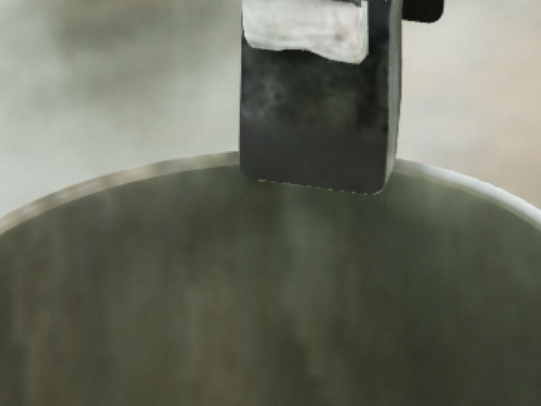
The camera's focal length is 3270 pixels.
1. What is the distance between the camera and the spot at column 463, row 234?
~19.0 in
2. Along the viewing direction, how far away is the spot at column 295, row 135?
~18.3 in
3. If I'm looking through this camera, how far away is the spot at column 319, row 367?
~20.0 in
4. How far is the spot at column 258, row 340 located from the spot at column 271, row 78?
~2.4 in
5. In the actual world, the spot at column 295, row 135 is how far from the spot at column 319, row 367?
~2.2 in
